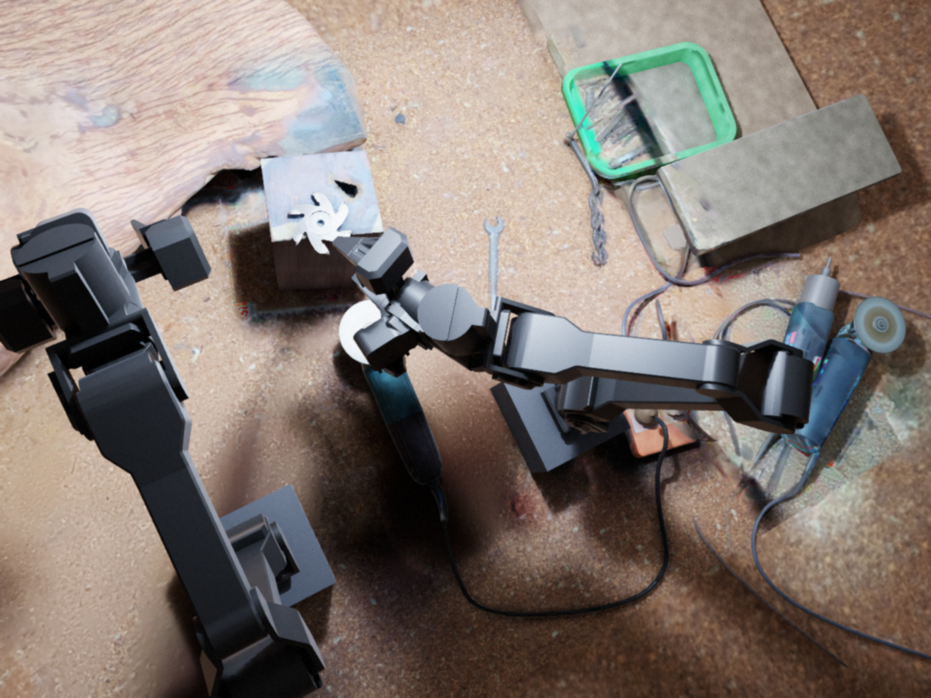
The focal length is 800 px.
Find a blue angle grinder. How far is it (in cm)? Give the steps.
Position in the image: (826, 403)
Endpoints: (792, 445), (893, 302)
Apparent span = sqrt((893 - 792)^2 + (445 - 302)^2) = 175 px
Physical span ≈ 28.7 cm
Depth = focal length * physical span / apparent span = 800 * 28.7 / 175 = 131.2 cm
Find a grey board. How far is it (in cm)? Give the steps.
Position in the image: (713, 214)
Endpoints: (761, 130), (796, 216)
Apparent span = sqrt((796 - 761)^2 + (216 - 130)^2) = 93 px
Physical span ≈ 14.7 cm
Depth = focal length * physical span / apparent span = 800 * 14.7 / 93 = 126.5 cm
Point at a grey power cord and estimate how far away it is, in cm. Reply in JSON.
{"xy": [708, 276], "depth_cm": 129.8}
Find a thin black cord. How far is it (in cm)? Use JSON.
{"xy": [569, 613], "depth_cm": 116.9}
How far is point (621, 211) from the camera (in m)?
1.305
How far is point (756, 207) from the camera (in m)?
1.222
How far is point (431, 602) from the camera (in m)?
1.142
